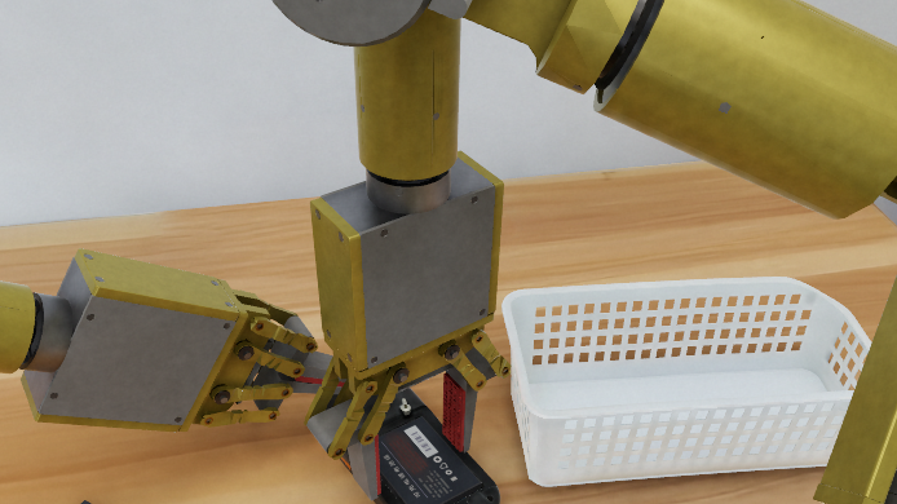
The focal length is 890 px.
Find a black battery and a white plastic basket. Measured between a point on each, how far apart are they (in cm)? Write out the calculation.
Black battery: at (402, 458), depth ≈ 61.0 cm
White plastic basket: at (727, 405), depth ≈ 56.3 cm
Offset in the image plane ≈ 21.1 cm
Depth offset = 61.0 - 56.3 = 4.7 cm
Straight-line distance = √(offset in the image plane² + depth offset²) = √(21.1² + 4.7²) = 21.6 cm
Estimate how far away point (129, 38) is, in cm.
75.1
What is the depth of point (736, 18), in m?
0.303
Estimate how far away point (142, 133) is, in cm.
80.8
